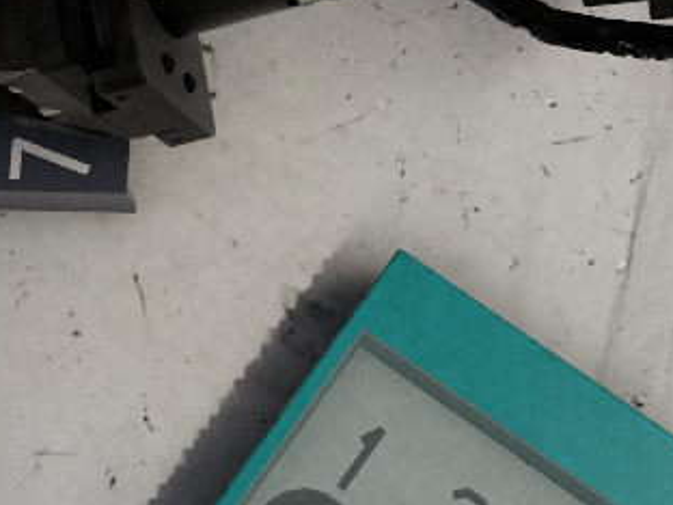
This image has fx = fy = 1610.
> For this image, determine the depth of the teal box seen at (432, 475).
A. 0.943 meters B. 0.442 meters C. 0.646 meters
B
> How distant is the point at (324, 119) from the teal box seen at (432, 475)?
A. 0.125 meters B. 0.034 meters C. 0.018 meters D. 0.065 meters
A
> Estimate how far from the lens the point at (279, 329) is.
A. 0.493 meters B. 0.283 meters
A
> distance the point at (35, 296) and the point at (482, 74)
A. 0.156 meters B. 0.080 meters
A
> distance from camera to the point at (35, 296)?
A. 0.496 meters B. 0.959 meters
A
